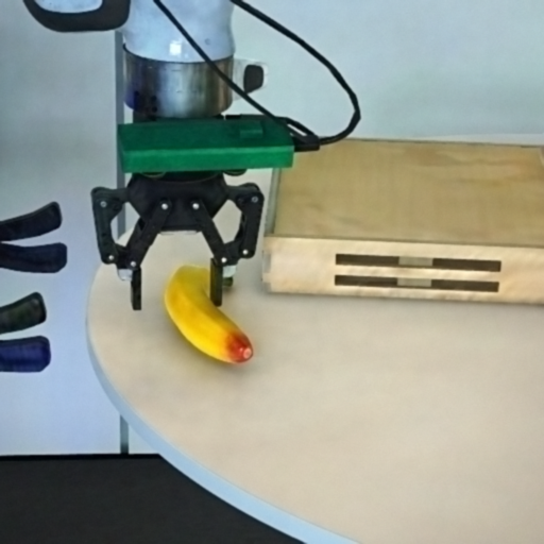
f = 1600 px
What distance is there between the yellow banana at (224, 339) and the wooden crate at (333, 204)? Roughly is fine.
~0.3 m
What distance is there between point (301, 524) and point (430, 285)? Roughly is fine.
~0.4 m
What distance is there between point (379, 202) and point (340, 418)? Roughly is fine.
~0.3 m
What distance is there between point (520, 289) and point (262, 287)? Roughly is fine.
~0.2 m
